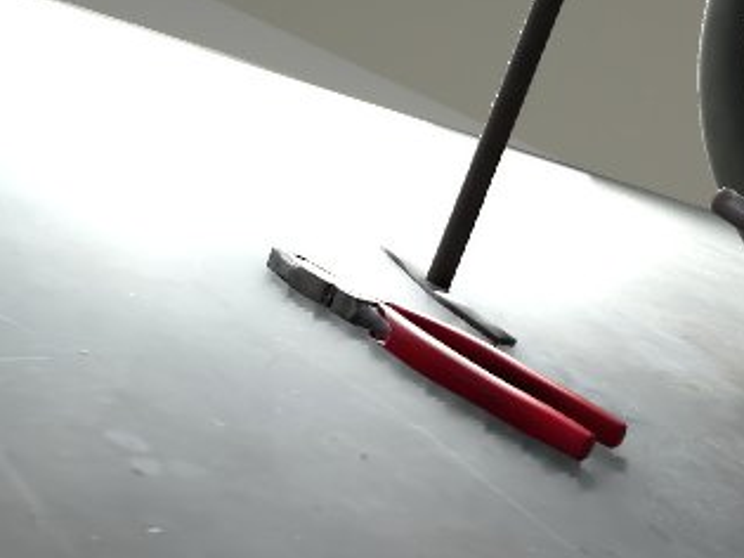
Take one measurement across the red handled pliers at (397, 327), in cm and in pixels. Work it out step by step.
Actual size ≈ 22.7 cm
Edge pixels: (269, 255), (613, 449)
Size in pixels = √((613 - 269)² + (449 - 255)²) = 395 px
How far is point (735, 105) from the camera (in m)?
0.839
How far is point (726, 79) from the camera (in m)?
0.845
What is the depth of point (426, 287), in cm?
69.1
